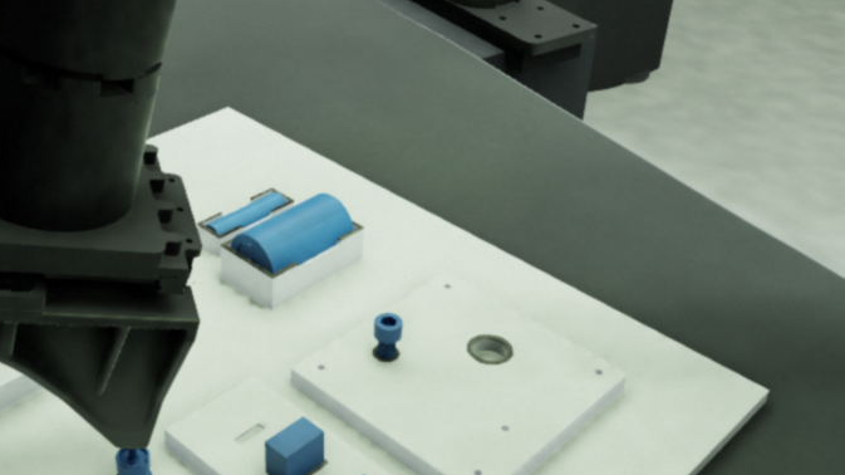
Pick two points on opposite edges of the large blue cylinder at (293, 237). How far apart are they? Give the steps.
Actual size: about 2.9 cm
Edges: (280, 212), (305, 261)
Size in the image = sqrt((305 - 280)^2 + (261 - 212)^2) = 55 px
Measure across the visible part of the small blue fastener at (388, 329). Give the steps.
Actual size: about 2.2 cm
Edges: (388, 312), (388, 359)
Size in the image = 359 - 312 = 47 px
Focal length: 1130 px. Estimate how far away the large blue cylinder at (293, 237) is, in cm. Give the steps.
Distance = focal length * actual size / size in the image = 1130 * 2.9 / 55 = 59.6 cm
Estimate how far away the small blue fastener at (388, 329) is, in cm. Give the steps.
Distance = focal length * actual size / size in the image = 1130 * 2.2 / 47 = 52.9 cm
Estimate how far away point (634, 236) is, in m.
0.648
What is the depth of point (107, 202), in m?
0.363
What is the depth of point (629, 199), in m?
0.684
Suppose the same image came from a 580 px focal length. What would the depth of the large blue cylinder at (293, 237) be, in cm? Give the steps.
Distance = focal length * actual size / size in the image = 580 * 2.9 / 55 = 30.6 cm
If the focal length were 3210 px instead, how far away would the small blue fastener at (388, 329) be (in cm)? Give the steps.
Distance = focal length * actual size / size in the image = 3210 * 2.2 / 47 = 150.3 cm
